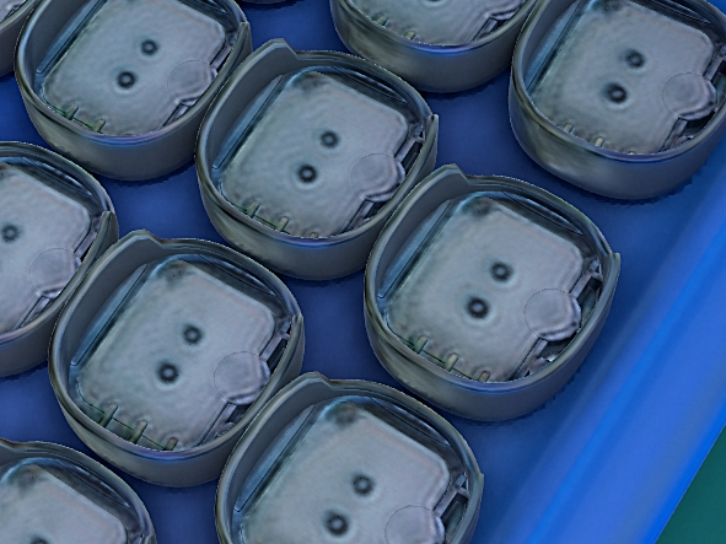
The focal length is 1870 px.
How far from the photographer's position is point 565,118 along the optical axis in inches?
8.76

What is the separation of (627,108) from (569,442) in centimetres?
4.5

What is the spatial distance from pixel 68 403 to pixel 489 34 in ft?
0.215

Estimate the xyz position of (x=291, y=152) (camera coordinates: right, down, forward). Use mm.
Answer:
(-8, -14, 221)

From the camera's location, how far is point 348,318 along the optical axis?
218 millimetres

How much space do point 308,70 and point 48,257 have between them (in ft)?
0.129

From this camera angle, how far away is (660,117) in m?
0.223

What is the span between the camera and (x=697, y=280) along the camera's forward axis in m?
0.196

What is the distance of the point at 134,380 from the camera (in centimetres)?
20.9

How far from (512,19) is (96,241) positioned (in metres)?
0.056

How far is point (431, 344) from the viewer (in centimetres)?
21.0

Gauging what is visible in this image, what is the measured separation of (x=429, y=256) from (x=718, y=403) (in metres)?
0.040

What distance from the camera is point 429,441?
0.676 ft

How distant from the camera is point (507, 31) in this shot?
0.221m

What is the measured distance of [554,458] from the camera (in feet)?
0.658

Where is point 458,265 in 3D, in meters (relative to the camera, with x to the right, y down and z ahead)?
(0.011, -0.001, 0.215)

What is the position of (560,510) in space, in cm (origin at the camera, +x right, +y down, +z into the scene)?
(1.9, 2.3, 18.6)

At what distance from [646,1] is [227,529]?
0.277 feet
